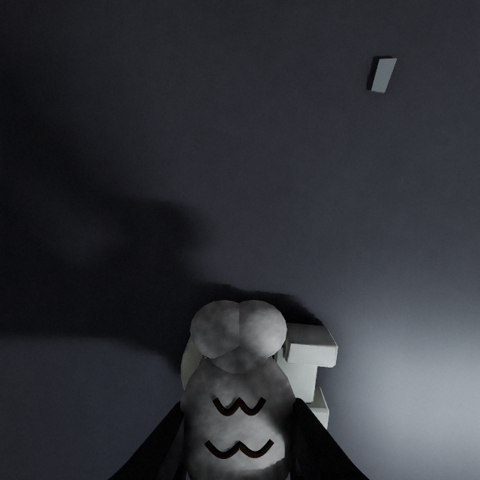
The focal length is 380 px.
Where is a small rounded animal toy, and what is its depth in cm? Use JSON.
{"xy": [231, 445], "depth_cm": 9.1}
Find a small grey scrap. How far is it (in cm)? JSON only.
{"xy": [377, 86], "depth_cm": 12.1}
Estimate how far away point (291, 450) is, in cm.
9.6
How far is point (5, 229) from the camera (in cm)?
13.2
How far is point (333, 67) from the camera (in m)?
0.123
